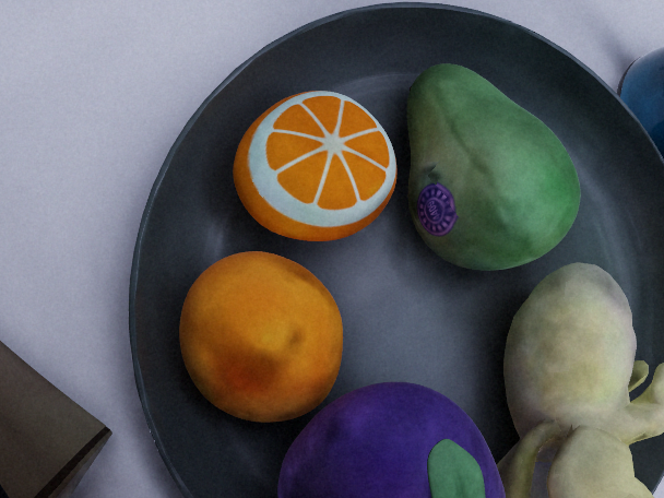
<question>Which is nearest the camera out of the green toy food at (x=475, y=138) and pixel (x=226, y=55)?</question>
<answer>The green toy food at (x=475, y=138).</answer>
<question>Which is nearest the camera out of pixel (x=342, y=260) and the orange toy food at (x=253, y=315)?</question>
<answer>The orange toy food at (x=253, y=315).</answer>
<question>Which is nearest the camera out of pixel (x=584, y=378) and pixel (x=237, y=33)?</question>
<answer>Pixel (x=584, y=378).</answer>
